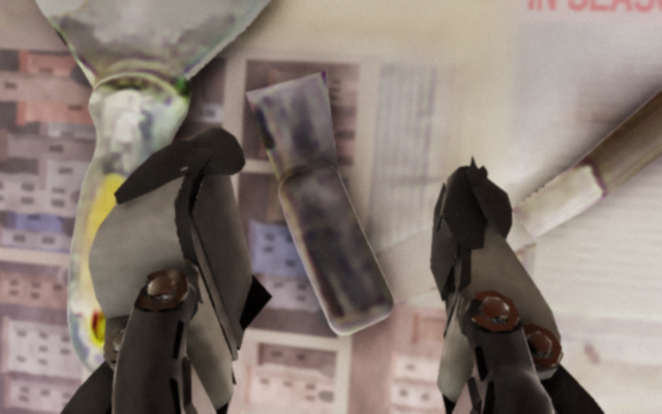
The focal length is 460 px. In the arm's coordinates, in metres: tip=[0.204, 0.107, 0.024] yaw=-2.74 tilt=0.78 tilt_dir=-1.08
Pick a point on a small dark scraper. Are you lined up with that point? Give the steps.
Small dark scraper: pixel (317, 240)
Going straight down, the gripper lands at: (353, 185)
Offset right in the image ≈ -0.013 m
Offset up in the image ≈ -0.020 m
Image right, in the arm's axes = (cos(yaw), sin(yaw)) = (cos(-2.74), sin(-2.74)) = (-0.920, -0.391)
Image up, in the arm's axes = (-sin(yaw), cos(yaw)) = (0.391, -0.920)
Move = offset right · image right + offset up · image up = -0.013 · (-0.920, -0.391) + (-0.020) · (0.391, -0.920) = (0.004, 0.023) m
New position = tip + move = (0.204, 0.107) + (0.004, 0.023) = (0.208, 0.130) m
Length of the move = √(0.004² + 0.023²) = 0.023 m
Lined up (within 0.02 m)? 0.023 ≥ 0.02, so no
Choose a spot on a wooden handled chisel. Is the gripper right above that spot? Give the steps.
Wooden handled chisel: pixel (541, 208)
Going straight down, the gripper lands at: (353, 185)
Offset right in the image ≈ 0.067 m
Offset up in the image ≈ -0.008 m
Image right, in the arm's axes = (cos(yaw), sin(yaw)) = (cos(-2.74), sin(-2.74)) = (-0.920, -0.391)
Image up, in the arm's axes = (-sin(yaw), cos(yaw)) = (0.391, -0.920)
Move = offset right · image right + offset up · image up = 0.067 · (-0.920, -0.391) + (-0.008) · (0.391, -0.920) = (-0.065, -0.019) m
New position = tip + move = (0.204, 0.107) + (-0.065, -0.019) = (0.139, 0.088) m
Length of the move = √((-0.065)² + (-0.019)²) = 0.068 m
Lined up (within 0.02 m)? 0.068 ≥ 0.02, so no
